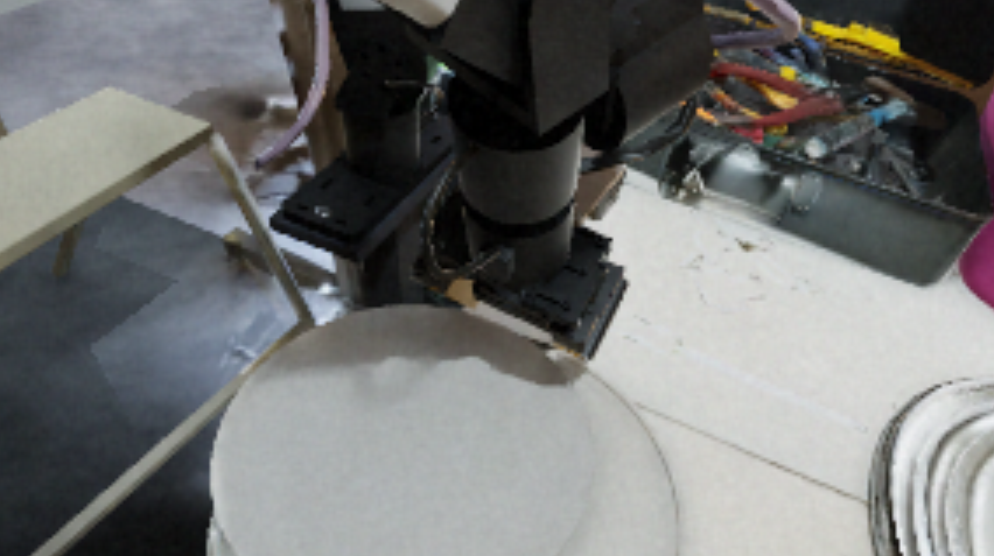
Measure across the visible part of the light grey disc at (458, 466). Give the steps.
Real size ~ 20.8 cm
Endpoints: (210, 466), (594, 466)
Apparent size = 594 - 210 = 384 px
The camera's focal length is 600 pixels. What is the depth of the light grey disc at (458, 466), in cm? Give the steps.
Depth = focal length * real size / apparent size = 600 * 20.8 / 384 = 32.5 cm
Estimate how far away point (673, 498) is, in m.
0.366
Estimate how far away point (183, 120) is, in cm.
108.4
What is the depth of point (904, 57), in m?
0.663
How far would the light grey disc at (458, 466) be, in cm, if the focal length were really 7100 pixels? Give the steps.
Depth = focal length * real size / apparent size = 7100 * 20.8 / 384 = 384.6 cm
